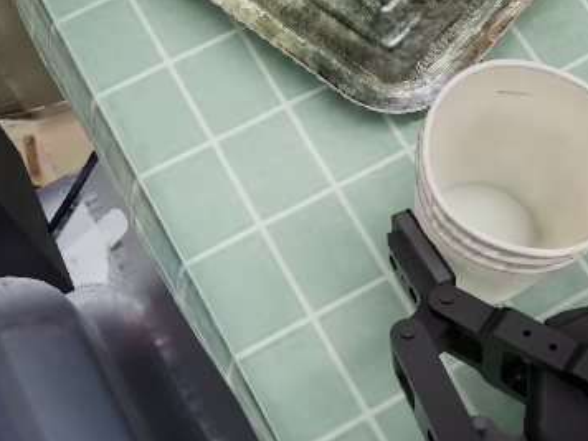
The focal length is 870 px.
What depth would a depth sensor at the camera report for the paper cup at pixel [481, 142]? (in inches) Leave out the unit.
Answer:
13.4
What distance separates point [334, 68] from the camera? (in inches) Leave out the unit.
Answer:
15.5
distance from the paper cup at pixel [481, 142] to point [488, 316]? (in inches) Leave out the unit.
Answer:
3.2
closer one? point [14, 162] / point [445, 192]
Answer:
point [445, 192]
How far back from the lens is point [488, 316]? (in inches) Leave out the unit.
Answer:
11.3
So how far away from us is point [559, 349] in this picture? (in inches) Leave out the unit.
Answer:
10.6
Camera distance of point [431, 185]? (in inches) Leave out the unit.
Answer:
11.2
